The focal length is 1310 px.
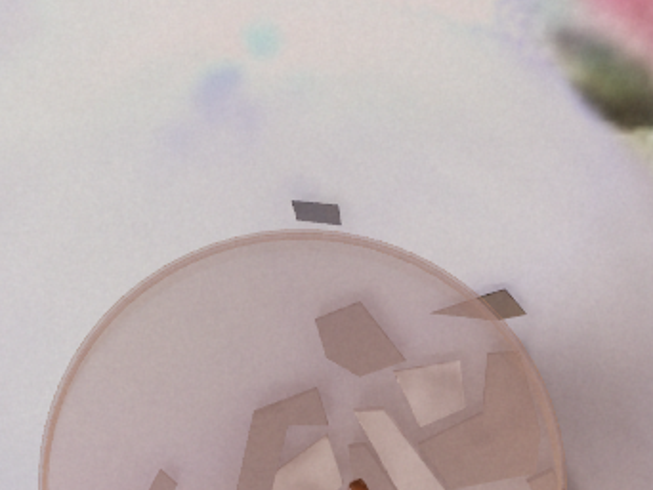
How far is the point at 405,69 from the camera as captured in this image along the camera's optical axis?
0.593 ft

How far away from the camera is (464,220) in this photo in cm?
18.6

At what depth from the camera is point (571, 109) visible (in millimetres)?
178

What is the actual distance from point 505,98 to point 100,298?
0.209 feet

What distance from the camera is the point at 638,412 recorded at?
187 millimetres

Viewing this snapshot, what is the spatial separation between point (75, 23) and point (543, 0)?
62 mm

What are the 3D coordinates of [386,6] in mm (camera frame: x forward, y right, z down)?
(176, 8, -32)

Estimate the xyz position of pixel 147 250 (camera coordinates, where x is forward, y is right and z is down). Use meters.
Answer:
(0.187, -0.026, 0.001)

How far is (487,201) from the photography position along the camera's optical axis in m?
0.185

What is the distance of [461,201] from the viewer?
18.5 centimetres

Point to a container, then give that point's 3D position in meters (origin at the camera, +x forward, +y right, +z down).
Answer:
[233,418], at (0.158, -0.011, 0.021)

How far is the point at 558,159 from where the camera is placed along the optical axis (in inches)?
7.15

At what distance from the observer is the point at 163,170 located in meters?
0.185
